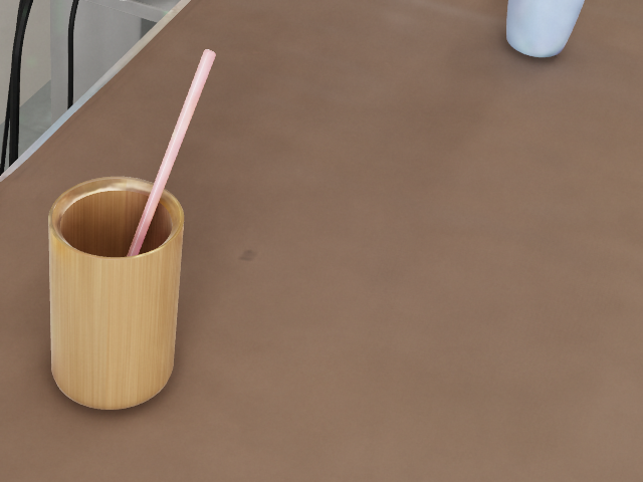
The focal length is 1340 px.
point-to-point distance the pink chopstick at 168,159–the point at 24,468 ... 209 mm
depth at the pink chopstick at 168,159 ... 823 mm
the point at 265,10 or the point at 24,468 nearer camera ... the point at 24,468
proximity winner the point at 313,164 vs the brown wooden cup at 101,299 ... the brown wooden cup at 101,299
